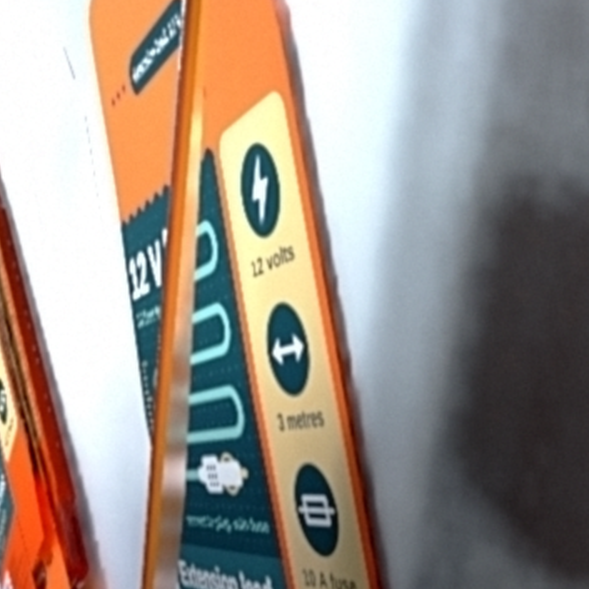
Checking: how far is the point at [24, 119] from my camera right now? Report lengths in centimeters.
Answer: I'd say 52.5 centimeters.
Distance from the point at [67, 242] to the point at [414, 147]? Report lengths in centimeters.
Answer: Roughly 28.4 centimeters.
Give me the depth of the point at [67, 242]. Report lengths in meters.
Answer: It's 0.480 meters away.
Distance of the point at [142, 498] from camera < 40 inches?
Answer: yep
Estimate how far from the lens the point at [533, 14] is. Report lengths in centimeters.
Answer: About 18.8 centimeters.
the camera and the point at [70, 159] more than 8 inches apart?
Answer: yep
